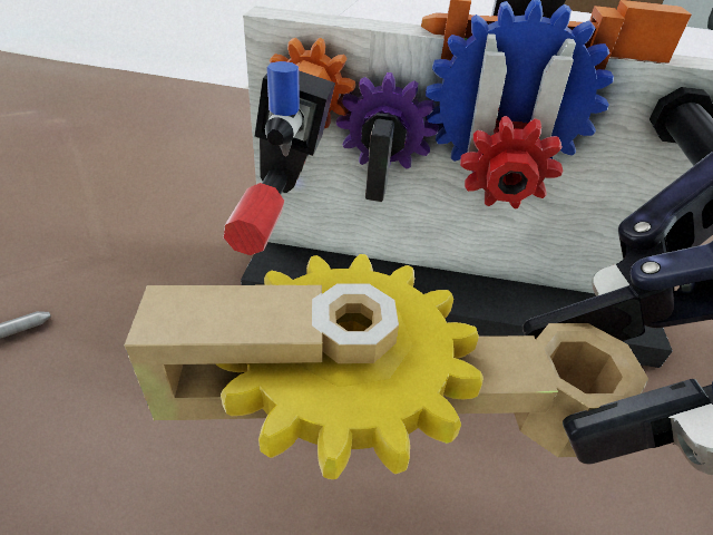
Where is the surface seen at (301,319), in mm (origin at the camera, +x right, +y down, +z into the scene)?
(-15, 14, 131)

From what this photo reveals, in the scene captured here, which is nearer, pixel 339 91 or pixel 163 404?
pixel 163 404

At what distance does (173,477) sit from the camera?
28.1cm

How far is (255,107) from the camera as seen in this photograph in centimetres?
34.0

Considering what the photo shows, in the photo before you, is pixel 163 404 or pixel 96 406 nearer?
pixel 163 404

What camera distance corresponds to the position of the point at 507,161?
26.5 cm

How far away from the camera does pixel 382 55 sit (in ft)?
0.997

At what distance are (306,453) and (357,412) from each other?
0.194 m

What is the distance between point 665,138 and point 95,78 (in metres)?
0.728

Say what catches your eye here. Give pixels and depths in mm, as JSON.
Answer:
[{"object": "crank", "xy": [313, 89], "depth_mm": 270}, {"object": "yellow gear", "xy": [345, 397], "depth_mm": 126}, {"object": "purple gear", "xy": [398, 98], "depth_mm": 305}, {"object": "red gear", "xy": [516, 159], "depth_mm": 265}, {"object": "blue gear wheel", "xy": [516, 48], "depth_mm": 275}, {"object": "wedge", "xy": [643, 31], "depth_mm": 275}]

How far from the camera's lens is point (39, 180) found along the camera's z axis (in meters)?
0.502

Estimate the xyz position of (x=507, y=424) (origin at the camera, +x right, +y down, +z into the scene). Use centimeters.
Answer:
(9.9, 10.3, 32.2)

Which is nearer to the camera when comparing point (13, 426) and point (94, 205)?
point (13, 426)

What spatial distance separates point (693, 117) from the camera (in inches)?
10.63

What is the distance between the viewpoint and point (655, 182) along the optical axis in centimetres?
32.6

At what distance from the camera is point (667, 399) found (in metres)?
0.136

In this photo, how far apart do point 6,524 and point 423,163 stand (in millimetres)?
323

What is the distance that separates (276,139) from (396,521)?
21.7cm
